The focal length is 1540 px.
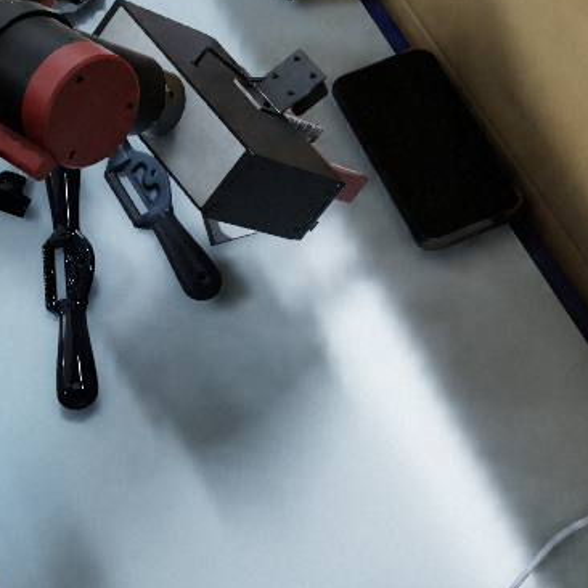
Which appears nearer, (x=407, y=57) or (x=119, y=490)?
(x=119, y=490)

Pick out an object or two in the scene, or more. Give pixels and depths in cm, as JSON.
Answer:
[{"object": "black phone", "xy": [442, 208], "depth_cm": 98.4}]

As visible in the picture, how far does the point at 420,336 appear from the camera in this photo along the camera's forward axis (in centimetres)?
94.9

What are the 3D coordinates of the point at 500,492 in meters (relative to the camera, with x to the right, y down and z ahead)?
(0.119, 0.115, 0.887)

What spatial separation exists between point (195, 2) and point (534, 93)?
1.012ft

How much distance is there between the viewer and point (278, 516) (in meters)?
0.891

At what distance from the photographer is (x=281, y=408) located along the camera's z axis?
0.930m

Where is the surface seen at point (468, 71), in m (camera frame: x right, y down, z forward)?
(0.113, -0.145, 1.012)

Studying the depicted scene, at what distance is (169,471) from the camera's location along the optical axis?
0.914 meters

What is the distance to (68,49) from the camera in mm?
661

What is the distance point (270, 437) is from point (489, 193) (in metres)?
0.215

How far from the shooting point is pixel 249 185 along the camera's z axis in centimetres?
80.5

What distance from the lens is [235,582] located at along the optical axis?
2.858 feet

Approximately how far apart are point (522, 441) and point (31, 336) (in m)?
0.316

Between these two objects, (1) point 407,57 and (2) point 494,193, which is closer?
(2) point 494,193

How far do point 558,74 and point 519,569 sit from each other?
0.911 ft

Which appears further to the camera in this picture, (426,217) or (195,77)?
(426,217)

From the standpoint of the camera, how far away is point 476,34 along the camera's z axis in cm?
96.9
